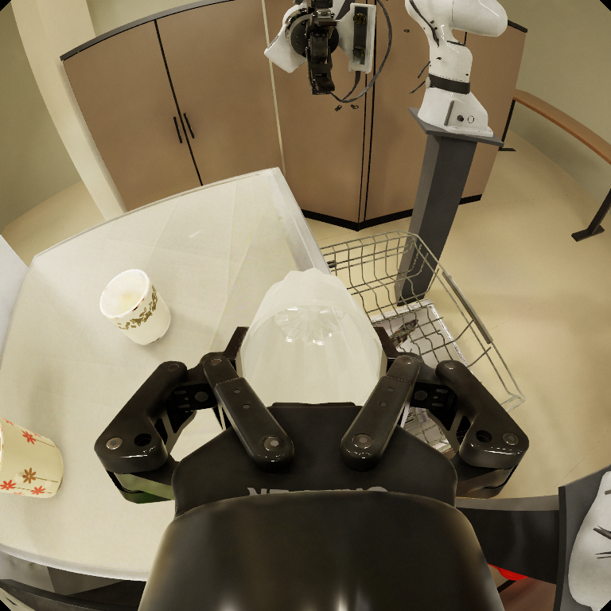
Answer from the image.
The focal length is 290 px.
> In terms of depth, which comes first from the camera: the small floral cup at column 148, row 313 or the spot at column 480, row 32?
the small floral cup at column 148, row 313
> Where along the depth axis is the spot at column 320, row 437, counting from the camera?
8.3 cm
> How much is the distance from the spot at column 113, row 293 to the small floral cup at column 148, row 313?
6.3 cm
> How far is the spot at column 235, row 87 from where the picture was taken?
101.4 cm
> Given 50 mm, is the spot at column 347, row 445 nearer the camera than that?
no
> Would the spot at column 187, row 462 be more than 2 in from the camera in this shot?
yes
